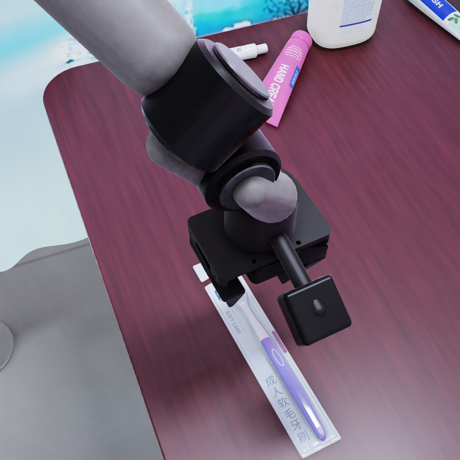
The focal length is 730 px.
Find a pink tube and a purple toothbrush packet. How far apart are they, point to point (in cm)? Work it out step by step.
Pink tube: pixel (279, 71), depth ≈ 90.7 cm
Purple toothbrush packet: pixel (300, 406), depth ≈ 65.5 cm
Gap in the image plane ≈ 35.5 cm
Depth gap = 90.7 - 65.5 = 25.2 cm
Straight-line distance = √(gap in the image plane² + depth gap²) = √(35.5² + 25.2²) = 43.5 cm
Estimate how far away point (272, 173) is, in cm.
48.7
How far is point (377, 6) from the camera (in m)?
0.925
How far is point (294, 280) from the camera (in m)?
0.543
